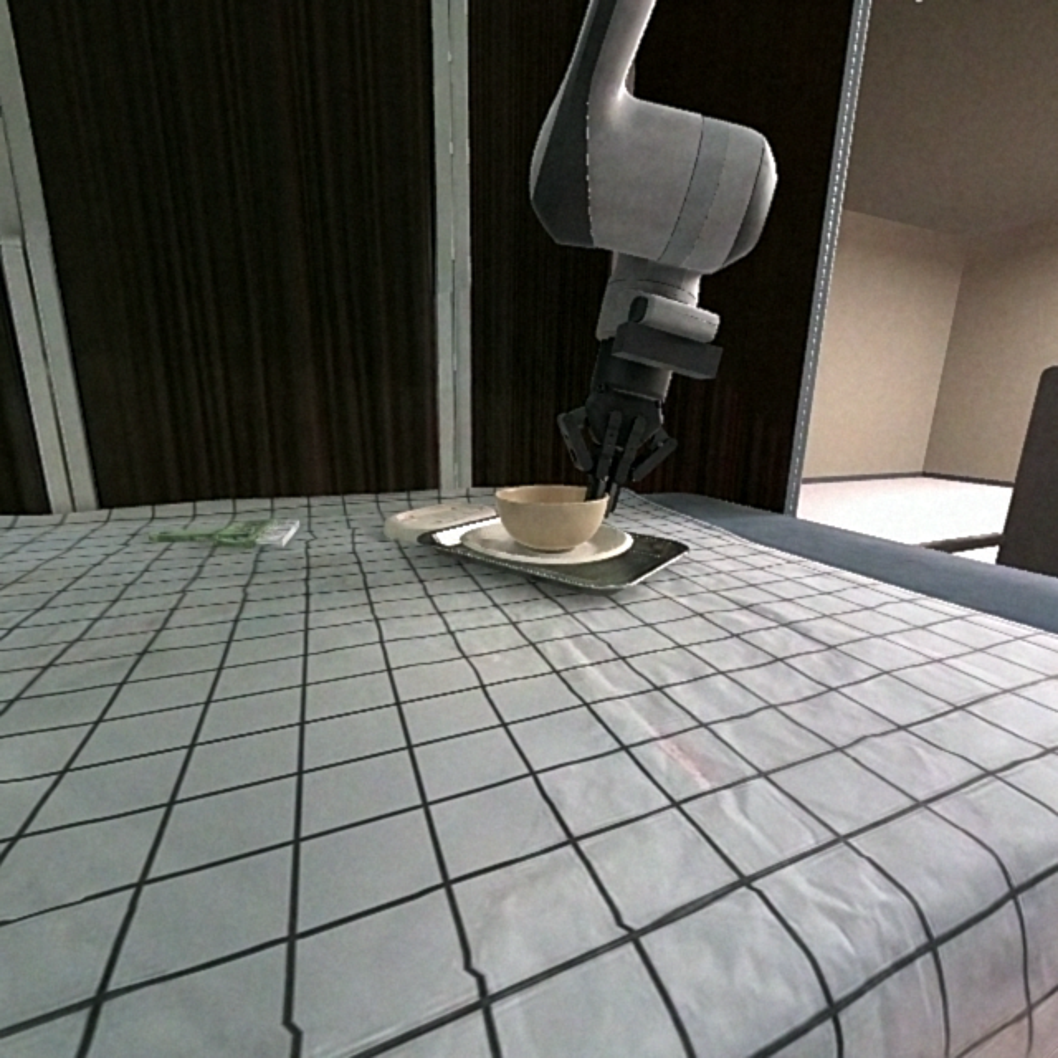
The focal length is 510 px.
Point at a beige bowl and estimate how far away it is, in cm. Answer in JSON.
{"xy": [576, 519], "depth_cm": 47.0}
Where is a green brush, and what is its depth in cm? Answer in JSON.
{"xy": [286, 529], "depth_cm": 60.1}
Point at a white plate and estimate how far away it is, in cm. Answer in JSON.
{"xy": [496, 541], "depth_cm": 56.0}
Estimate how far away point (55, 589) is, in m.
0.425
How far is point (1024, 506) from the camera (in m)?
1.116
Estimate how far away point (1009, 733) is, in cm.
25.5
